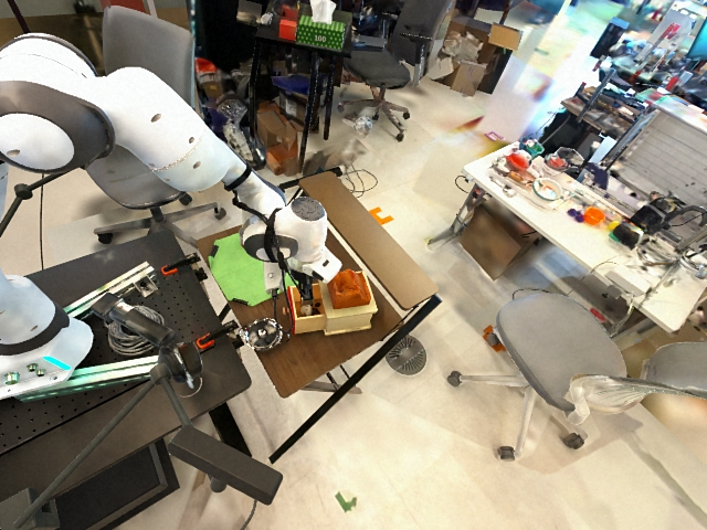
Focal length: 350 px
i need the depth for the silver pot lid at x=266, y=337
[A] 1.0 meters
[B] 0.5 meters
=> [A] 1.0 meters
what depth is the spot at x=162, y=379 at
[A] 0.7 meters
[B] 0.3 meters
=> [A] 0.7 meters
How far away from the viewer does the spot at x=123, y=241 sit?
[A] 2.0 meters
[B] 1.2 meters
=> [A] 2.0 meters
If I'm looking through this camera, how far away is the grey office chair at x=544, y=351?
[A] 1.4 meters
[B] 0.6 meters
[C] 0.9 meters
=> [A] 1.4 meters
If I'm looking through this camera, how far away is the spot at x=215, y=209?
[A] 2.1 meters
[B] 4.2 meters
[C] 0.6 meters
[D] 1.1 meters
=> [A] 2.1 meters
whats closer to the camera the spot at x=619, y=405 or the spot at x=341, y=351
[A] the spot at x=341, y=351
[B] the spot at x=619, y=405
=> [A] the spot at x=341, y=351
